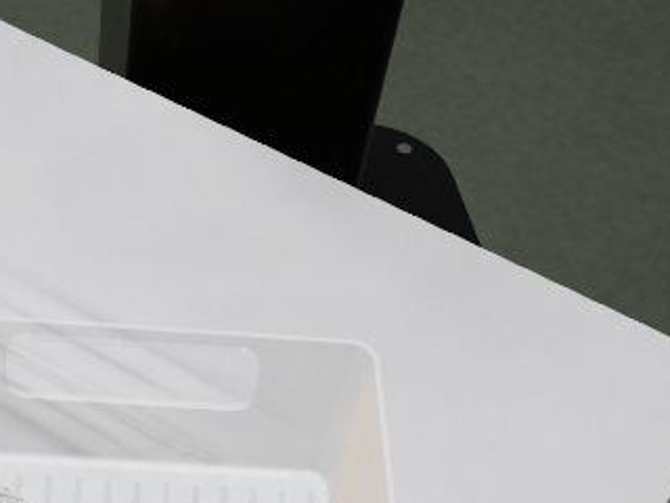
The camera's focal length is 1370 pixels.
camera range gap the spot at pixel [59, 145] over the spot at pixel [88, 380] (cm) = 9
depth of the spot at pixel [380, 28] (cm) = 70
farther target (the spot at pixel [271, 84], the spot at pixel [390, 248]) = spot at pixel [271, 84]
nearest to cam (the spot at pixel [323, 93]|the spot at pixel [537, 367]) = spot at pixel [537, 367]
